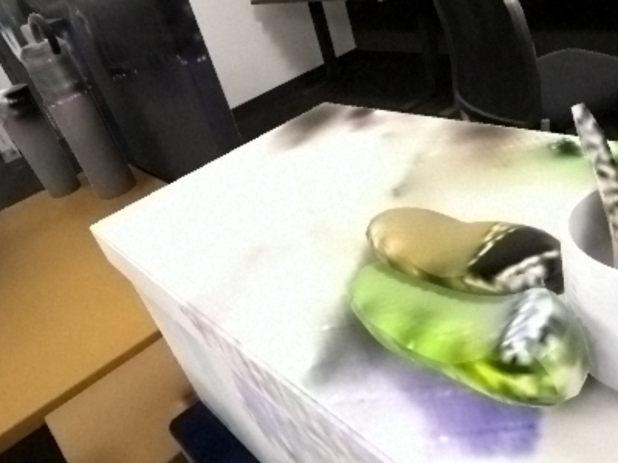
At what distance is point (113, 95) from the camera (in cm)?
142.0

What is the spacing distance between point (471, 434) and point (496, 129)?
0.30m

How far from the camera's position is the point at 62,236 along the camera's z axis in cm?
122.8

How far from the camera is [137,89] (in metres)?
1.26

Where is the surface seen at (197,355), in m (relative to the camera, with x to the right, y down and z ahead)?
(-0.092, 0.106, 0.488)

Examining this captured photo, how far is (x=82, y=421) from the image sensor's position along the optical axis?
74.7 centimetres

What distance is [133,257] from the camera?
0.45m

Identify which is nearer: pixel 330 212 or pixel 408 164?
pixel 330 212

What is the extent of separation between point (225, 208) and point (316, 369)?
0.22 meters

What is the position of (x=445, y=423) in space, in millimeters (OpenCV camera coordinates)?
(59, 82, 233)

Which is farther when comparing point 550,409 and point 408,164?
point 408,164

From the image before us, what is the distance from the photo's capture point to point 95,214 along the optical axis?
127.9cm

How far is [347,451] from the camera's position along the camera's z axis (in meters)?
0.26

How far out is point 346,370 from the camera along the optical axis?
0.908 ft

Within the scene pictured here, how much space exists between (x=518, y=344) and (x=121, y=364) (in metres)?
0.72

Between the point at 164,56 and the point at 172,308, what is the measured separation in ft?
2.43

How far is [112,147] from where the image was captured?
1.28 m

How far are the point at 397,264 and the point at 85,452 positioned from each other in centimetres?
55.9

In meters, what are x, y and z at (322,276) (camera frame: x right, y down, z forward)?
(0.011, 0.029, 0.351)

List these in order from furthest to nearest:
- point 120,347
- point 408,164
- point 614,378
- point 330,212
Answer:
point 120,347
point 408,164
point 330,212
point 614,378

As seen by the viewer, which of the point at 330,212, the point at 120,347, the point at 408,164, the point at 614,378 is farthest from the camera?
the point at 120,347

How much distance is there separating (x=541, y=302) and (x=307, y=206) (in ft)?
0.79
